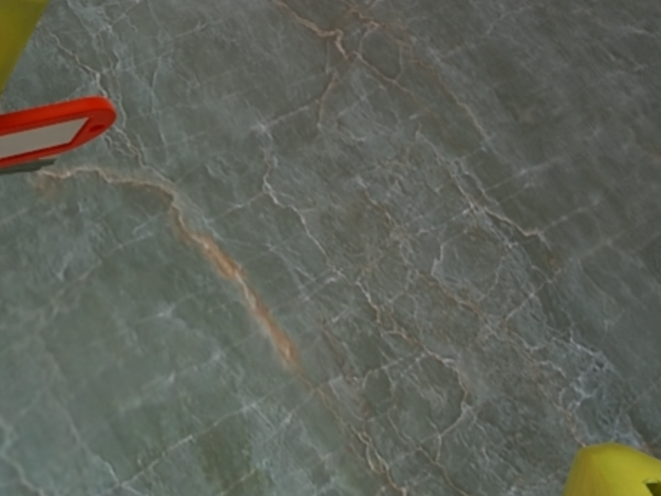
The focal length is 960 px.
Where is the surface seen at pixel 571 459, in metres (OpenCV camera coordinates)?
(0.070, 0.062, 0.287)

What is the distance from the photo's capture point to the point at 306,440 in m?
0.278

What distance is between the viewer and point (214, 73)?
1.124ft

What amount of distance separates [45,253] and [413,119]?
0.137 m

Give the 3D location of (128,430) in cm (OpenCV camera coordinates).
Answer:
(-5.8, 5.2, 27.1)

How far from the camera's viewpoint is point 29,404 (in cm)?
27.1

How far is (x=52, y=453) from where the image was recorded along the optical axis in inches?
10.42

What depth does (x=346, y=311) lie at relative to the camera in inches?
11.86

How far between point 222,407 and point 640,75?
0.207 m

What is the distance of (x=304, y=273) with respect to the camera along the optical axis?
12.05 inches

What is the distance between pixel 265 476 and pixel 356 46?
167 millimetres

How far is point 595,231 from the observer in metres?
0.331

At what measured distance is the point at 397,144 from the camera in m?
0.338

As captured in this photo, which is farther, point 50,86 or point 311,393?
point 50,86

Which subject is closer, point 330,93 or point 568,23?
point 330,93

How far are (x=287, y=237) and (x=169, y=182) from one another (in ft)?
0.143

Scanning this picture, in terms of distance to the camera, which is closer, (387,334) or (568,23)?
(387,334)
